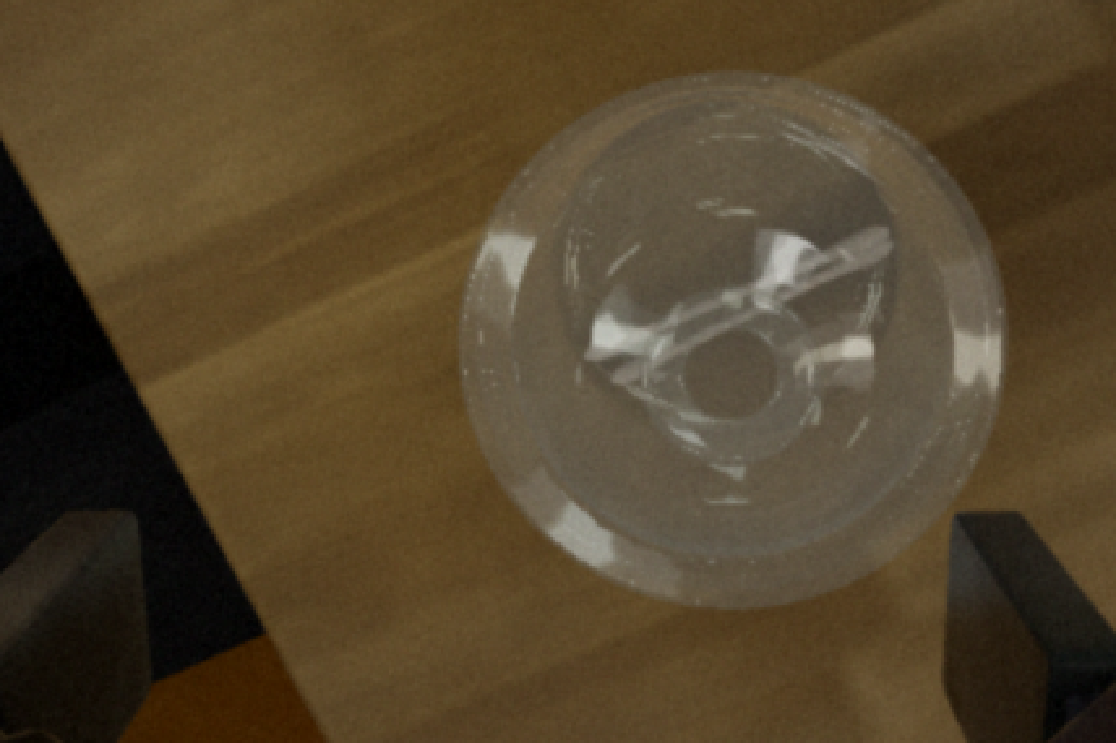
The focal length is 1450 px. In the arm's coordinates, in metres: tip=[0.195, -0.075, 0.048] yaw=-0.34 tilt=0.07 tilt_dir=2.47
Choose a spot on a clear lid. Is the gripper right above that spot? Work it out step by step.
Clear lid: at (809, 392)
Spot straight below the gripper: (597, 415)
Error right in the image ≈ 0.035 m
Error up in the image ≈ 0.007 m
Image right, in the arm's axes = (cos(yaw), sin(yaw)) = (cos(-0.34), sin(-0.34)) = (0.943, -0.333)
Image up, in the arm's axes = (-sin(yaw), cos(yaw)) = (0.333, 0.943)
Move = error right · image right + error up · image up = 0.035 · (0.943, -0.333) + 0.007 · (0.333, 0.943) = (0.035, -0.005) m
Goal = tip + move = (0.195, -0.075) + (0.035, -0.005) = (0.230, -0.080) m
Length of the move = √(0.035² + (-0.005)²) = 0.035 m
Lined up (within 0.02 m)? 0.035 ≥ 0.02, so no
